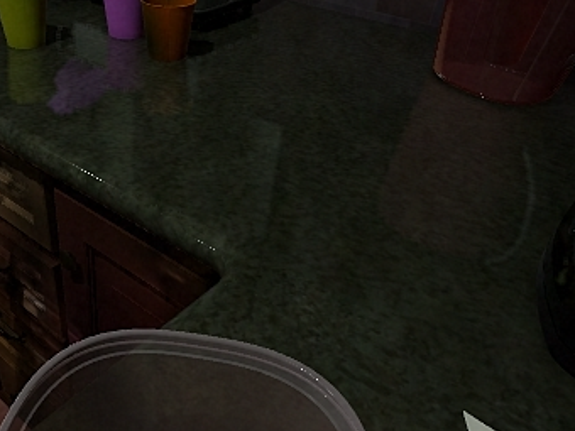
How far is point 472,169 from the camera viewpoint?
2.194 ft

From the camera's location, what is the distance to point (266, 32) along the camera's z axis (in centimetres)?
98.5

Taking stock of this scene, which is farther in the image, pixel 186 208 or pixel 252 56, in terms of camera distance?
pixel 252 56

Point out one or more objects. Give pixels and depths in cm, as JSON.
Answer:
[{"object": "orange cup", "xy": [164, 19], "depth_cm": 78.7}]

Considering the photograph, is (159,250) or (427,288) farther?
(159,250)

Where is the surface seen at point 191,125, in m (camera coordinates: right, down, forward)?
(-0.118, -0.109, 0.671)

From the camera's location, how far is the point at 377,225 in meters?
0.554

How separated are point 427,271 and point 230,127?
294 mm

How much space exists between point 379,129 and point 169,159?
0.877 ft

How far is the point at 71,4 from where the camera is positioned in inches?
40.19

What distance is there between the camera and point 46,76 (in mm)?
738

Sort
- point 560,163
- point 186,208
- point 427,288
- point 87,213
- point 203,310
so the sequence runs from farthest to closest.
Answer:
1. point 560,163
2. point 87,213
3. point 186,208
4. point 427,288
5. point 203,310

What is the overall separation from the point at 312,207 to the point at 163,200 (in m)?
0.145

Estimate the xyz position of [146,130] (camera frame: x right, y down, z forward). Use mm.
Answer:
(-169, -101, 646)

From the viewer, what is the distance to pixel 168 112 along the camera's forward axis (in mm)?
693

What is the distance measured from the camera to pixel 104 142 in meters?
0.610

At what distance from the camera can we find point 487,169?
2.208 feet

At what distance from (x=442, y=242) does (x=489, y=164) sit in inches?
6.95
